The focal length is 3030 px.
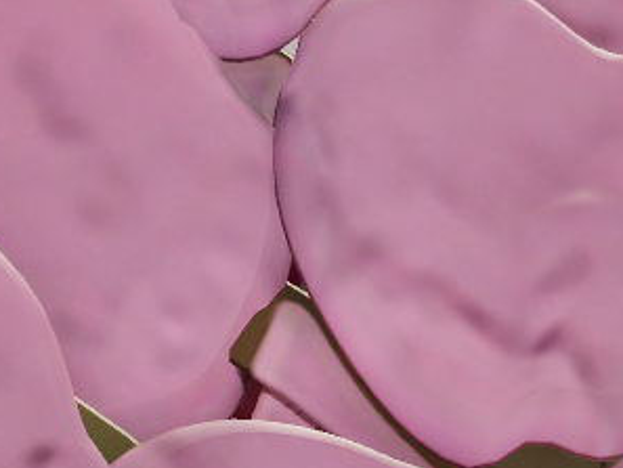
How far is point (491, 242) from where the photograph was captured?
1.368ft

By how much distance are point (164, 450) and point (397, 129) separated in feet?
0.252

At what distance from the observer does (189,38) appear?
1.343 ft

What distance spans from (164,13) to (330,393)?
0.186 ft

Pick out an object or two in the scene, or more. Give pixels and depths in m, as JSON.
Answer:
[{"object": "disc", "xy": [420, 219], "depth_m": 0.411}]

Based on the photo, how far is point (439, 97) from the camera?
0.428 m

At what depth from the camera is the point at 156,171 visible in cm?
39.5

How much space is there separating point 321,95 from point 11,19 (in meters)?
0.046

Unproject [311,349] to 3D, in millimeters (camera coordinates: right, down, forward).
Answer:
(0, 15, 396)

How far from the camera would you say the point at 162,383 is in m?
0.378

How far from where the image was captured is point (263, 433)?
371mm

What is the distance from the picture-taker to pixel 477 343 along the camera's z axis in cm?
40.3

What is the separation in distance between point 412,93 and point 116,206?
5.6cm

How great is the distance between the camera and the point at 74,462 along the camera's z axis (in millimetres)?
348

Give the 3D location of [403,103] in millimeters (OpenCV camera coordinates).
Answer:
(13, -18, 422)
